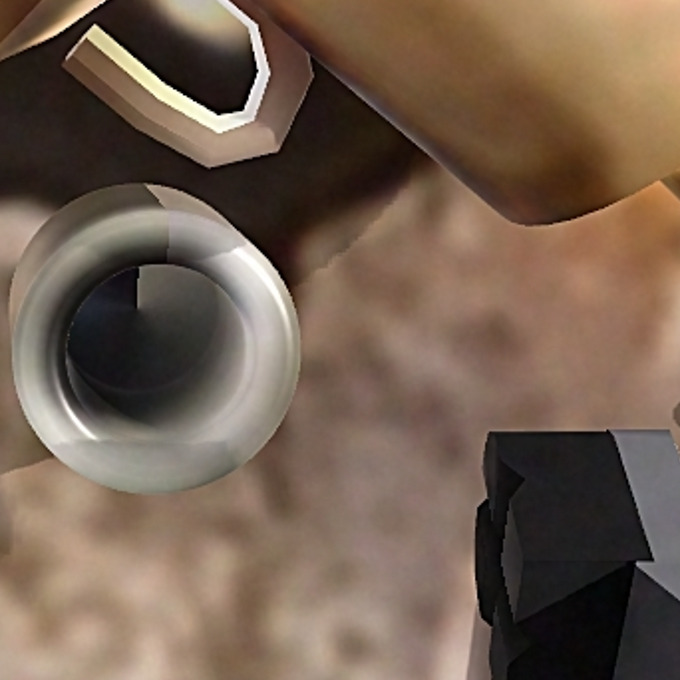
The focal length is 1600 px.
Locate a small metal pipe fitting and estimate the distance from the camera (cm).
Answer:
[98, 340], 18.7 cm

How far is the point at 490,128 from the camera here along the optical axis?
0.408ft

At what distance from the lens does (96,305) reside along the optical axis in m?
0.187

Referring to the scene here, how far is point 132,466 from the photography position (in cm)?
16.4

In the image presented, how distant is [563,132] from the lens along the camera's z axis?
0.121m

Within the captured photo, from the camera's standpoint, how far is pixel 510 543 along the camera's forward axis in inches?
4.92

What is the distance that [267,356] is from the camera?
0.539ft

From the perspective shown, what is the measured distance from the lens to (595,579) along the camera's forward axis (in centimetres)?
12.1

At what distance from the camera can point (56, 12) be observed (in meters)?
0.108
